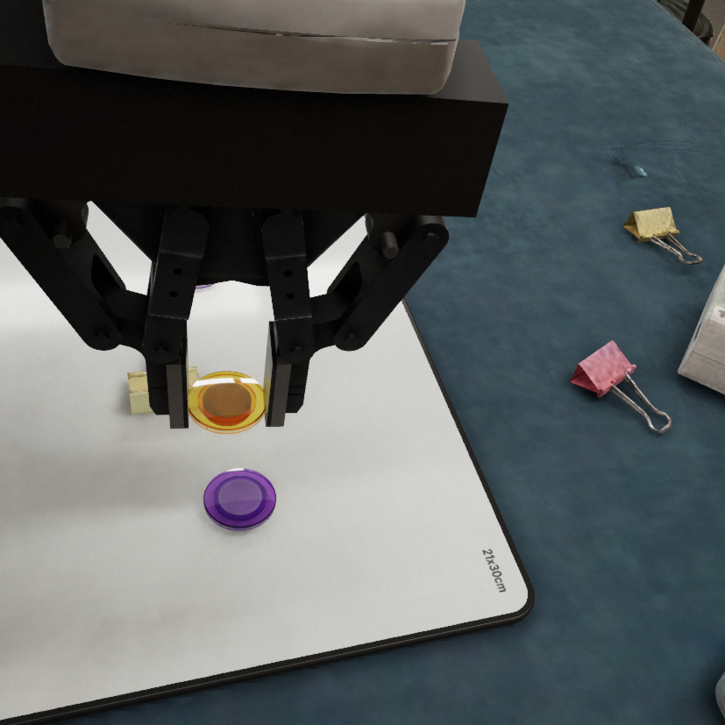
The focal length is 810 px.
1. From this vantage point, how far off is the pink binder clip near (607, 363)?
~429 millimeters
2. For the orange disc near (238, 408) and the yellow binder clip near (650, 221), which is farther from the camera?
the yellow binder clip
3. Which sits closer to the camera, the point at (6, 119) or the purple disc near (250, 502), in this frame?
the point at (6, 119)
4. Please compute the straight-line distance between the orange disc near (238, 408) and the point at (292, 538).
~66 millimeters
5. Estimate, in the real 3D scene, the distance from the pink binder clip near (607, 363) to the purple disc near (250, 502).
~209 millimeters
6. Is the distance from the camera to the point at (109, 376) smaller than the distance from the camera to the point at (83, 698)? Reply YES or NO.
NO
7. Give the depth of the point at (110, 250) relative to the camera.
~447 millimeters
